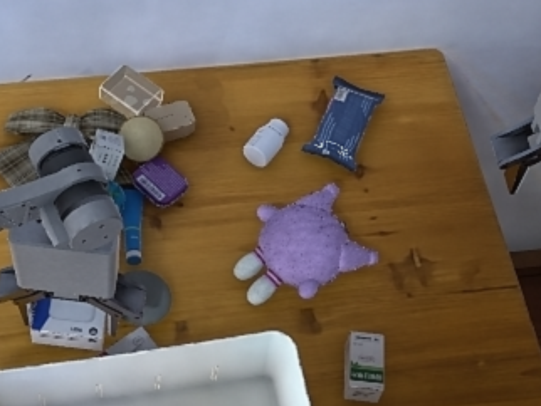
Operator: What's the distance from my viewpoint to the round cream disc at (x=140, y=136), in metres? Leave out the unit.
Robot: 1.36
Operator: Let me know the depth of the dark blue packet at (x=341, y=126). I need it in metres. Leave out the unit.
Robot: 1.41
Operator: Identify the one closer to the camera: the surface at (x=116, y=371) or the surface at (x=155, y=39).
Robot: surface at (x=116, y=371)
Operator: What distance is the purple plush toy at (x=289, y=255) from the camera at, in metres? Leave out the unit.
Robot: 1.29
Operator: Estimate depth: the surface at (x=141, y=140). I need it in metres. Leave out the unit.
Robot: 1.36
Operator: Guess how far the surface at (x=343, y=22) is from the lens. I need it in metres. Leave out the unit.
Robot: 1.45
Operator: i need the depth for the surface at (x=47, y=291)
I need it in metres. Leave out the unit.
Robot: 1.15
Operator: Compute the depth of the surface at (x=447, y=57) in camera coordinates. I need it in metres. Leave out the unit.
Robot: 1.55
